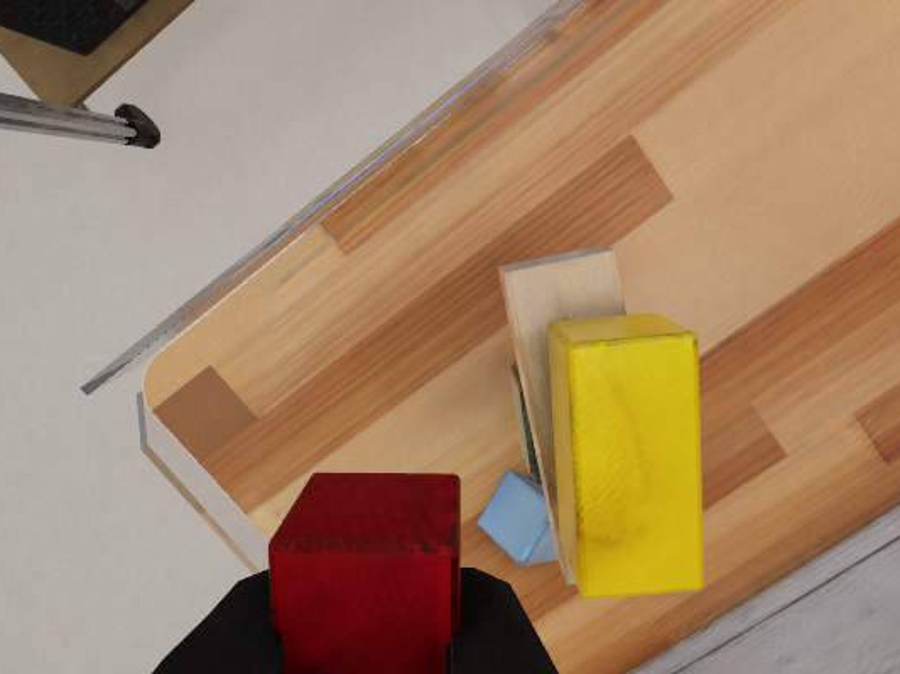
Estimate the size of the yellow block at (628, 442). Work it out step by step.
Physical span ≈ 6.4 cm
Opposite edges: (621, 316), (638, 594)
Apparent span = √((638 − 621)² + (594 − 316)²) = 279 px
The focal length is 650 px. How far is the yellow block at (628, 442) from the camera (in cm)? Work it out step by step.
Depth = focal length × physical span ÷ apparent span = 650 × 6.4 ÷ 279 = 14.9 cm
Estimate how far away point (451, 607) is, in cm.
10.0
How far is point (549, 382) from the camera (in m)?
0.170
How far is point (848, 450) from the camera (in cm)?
27.8
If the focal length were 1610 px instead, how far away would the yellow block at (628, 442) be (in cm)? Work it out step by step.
Depth = focal length × physical span ÷ apparent span = 1610 × 6.4 ÷ 279 = 36.9 cm
